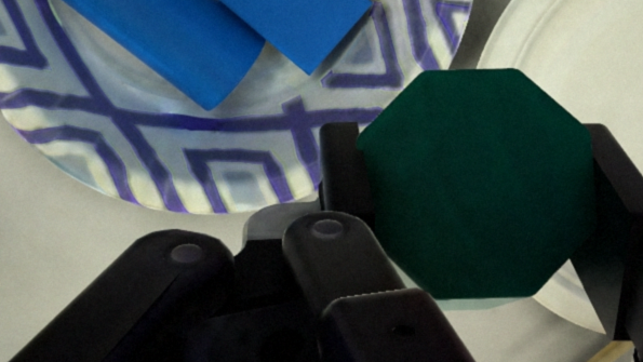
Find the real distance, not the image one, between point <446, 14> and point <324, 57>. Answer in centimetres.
4.0 cm
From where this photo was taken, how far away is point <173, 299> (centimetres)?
11.2 cm
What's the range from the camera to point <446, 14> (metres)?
0.269 m
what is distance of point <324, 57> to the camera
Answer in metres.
0.286 m
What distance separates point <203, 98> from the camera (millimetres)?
280 mm
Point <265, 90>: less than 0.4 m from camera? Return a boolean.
True
